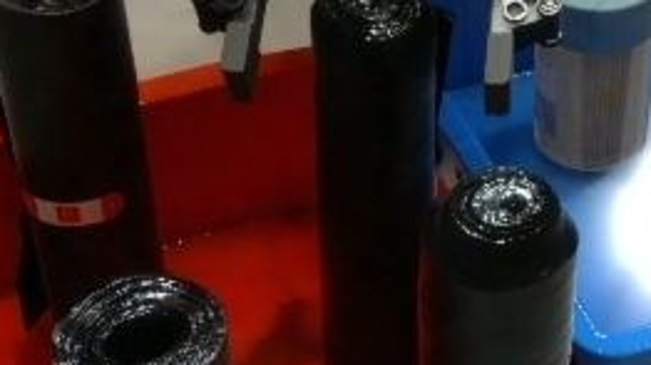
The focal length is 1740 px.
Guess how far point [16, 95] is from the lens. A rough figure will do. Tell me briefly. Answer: Depth: 57 centimeters.
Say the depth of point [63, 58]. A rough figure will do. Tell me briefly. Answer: 56 centimeters, roughly.
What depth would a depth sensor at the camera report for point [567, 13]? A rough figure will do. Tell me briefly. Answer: Looks like 67 centimeters.
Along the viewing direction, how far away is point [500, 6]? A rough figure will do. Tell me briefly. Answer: 53 centimeters from the camera.
